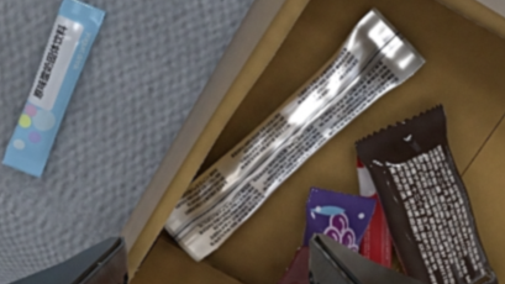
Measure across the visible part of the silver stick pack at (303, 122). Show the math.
Physical size ≈ 15.5 cm
Edge pixels: (176, 241), (400, 33)
Apparent size = √((400 − 176)² + (241 − 33)²) = 306 px
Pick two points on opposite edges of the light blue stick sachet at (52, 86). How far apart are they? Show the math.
Physical size ≈ 2.1 cm
Edge pixels: (34, 79), (72, 94)
Apparent size = √((72 − 34)² + (94 − 79)²) = 41 px
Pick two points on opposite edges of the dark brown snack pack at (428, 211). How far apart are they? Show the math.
Physical size ≈ 4.4 cm
Edge pixels: (386, 225), (470, 199)
Apparent size = √((470 − 386)² + (225 − 199)²) = 88 px
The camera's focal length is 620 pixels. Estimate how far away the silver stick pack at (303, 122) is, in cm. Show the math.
Depth = focal length × physical size ÷ apparent size = 620 × 15.5 ÷ 306 = 31.4 cm
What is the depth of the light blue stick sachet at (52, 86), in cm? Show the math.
Depth = focal length × physical size ÷ apparent size = 620 × 2.1 ÷ 41 = 31.8 cm
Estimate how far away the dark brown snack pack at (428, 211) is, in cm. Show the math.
Depth = focal length × physical size ÷ apparent size = 620 × 4.4 ÷ 88 = 31.0 cm
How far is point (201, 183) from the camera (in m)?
0.315
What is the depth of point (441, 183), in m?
0.307
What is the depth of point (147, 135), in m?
0.346
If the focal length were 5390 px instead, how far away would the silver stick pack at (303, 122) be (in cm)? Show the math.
Depth = focal length × physical size ÷ apparent size = 5390 × 15.5 ÷ 306 = 273.0 cm
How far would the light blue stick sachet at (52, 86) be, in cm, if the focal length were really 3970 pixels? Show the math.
Depth = focal length × physical size ÷ apparent size = 3970 × 2.1 ÷ 41 = 203.3 cm
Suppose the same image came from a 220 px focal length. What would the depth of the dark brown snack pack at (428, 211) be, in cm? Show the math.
Depth = focal length × physical size ÷ apparent size = 220 × 4.4 ÷ 88 = 11.0 cm
